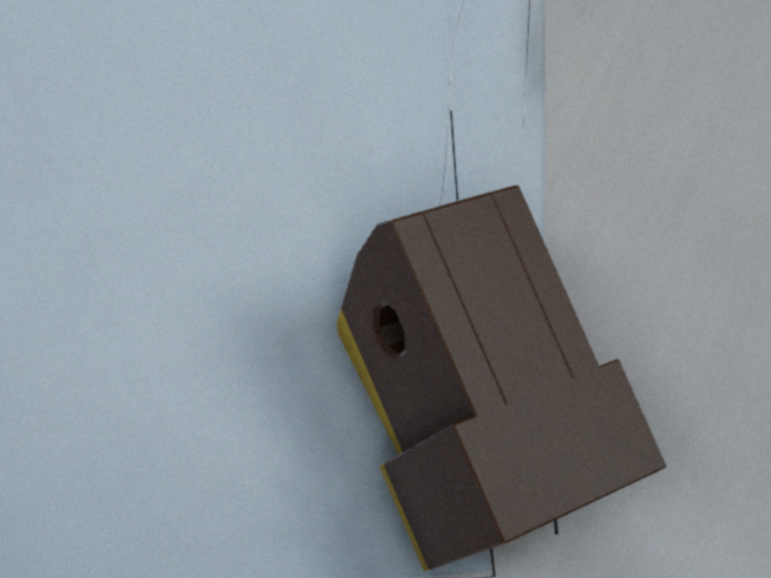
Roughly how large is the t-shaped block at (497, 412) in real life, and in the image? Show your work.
Physical size ≈ 5.0 cm
Edge pixels: (409, 213), (547, 523)
Size in pixels = √((547 − 409)² + (523 − 213)²) = 339 px
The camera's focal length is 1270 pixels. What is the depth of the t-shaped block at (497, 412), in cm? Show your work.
Depth = focal length × physical size ÷ size in pixels = 1270 × 5.0 ÷ 339 = 18.7 cm
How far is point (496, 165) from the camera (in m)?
0.239
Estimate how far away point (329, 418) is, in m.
0.206
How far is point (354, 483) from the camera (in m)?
0.204
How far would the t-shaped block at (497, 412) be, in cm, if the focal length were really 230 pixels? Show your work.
Depth = focal length × physical size ÷ size in pixels = 230 × 5.0 ÷ 339 = 3.4 cm
